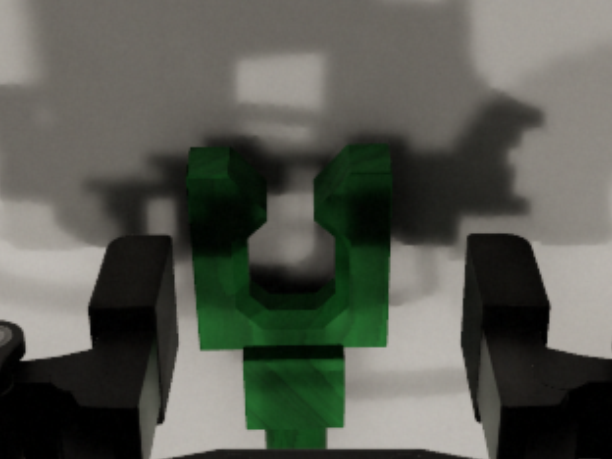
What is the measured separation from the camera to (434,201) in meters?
0.173

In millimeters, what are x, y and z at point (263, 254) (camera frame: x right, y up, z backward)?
(-6, -4, -179)

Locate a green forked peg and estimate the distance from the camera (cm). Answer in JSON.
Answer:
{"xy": [342, 316], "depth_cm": 17.0}

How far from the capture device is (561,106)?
16.4cm

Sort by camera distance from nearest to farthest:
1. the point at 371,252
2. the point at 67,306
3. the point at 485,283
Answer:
the point at 485,283, the point at 371,252, the point at 67,306

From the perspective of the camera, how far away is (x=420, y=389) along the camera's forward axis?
7.68 inches

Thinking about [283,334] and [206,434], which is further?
[206,434]

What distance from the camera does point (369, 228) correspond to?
0.529 ft

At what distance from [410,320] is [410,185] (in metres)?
0.026

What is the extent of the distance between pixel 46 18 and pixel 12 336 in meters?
0.046

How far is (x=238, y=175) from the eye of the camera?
159 mm

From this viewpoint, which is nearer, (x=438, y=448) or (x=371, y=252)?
(x=371, y=252)

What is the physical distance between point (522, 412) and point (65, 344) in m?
0.087

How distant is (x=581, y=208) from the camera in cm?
17.4

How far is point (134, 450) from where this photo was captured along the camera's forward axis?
13.0cm

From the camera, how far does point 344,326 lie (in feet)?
0.562

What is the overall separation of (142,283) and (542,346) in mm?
49

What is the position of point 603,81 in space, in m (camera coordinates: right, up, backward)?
(0.042, 0.021, -0.162)
